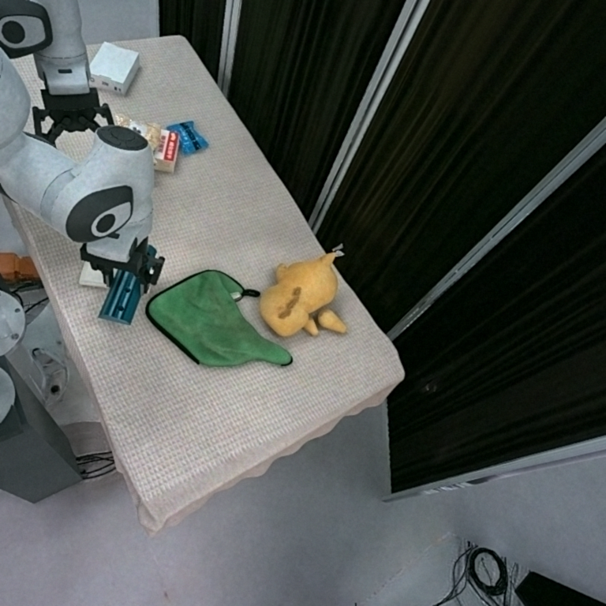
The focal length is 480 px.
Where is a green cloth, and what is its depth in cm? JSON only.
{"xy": [203, 318], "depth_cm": 100.0}
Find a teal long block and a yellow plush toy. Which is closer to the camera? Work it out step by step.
Teal long block: at (128, 298), depth: about 90.7 cm
Yellow plush toy: at (293, 288), depth: about 101.2 cm
Depths: 90.7 < 101.2
Closer: teal long block
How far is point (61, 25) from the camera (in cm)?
77.5
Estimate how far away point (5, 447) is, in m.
0.892
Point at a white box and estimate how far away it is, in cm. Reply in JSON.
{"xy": [115, 74], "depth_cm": 122.5}
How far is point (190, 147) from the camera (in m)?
1.216
